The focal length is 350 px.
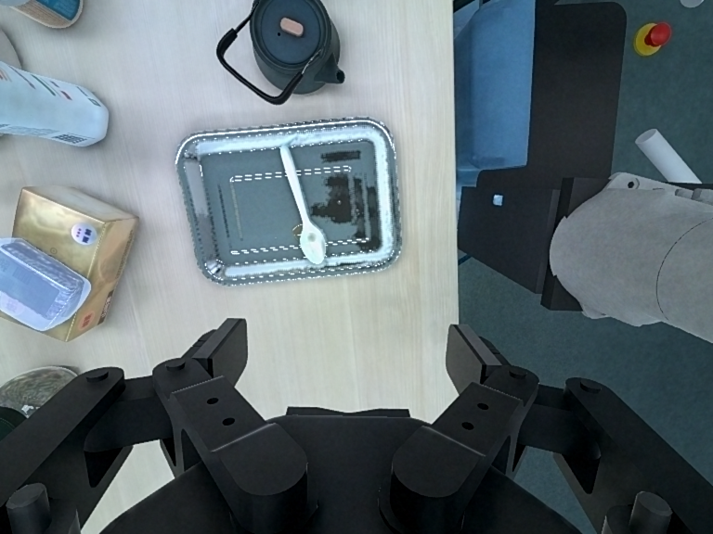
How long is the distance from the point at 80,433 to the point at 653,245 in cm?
41.9

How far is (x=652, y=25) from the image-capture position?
0.740 metres

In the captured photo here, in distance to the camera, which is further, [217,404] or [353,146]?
[353,146]

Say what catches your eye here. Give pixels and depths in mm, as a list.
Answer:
- white bottle (48, 105): 325 mm
- dark teapot (288, 76): 362 mm
- translucent plastic case (45, 298): 354 mm
- silver metal tray (232, 198): 434 mm
- white spoon (315, 242): 448 mm
- gold box (69, 235): 371 mm

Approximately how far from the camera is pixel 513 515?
60 millimetres

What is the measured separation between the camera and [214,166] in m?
0.423

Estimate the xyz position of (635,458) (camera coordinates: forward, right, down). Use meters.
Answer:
(0.073, 0.059, 0.040)

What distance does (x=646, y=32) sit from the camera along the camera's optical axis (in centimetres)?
74.3

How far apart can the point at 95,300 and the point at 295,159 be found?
0.293m

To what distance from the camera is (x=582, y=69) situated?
937mm

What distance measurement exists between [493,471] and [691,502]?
0.034 meters

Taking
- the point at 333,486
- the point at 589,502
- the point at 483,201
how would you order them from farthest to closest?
the point at 483,201
the point at 589,502
the point at 333,486

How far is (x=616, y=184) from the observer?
0.421 m

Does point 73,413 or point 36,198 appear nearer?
point 73,413

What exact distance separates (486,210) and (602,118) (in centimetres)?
62.6

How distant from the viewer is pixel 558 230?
1.432 feet

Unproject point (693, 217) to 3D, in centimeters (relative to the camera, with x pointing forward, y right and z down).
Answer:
(31.4, 30.4, -4.5)

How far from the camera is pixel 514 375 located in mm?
102
